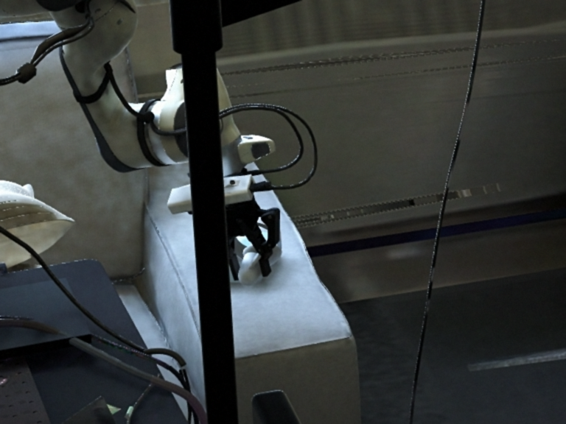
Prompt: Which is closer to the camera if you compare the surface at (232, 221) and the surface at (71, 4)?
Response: surface at (71, 4)

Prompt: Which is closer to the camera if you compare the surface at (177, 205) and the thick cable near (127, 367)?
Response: thick cable near (127, 367)

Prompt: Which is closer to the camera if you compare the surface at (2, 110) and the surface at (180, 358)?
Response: surface at (180, 358)

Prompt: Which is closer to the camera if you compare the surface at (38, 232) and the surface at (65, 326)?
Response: surface at (65, 326)

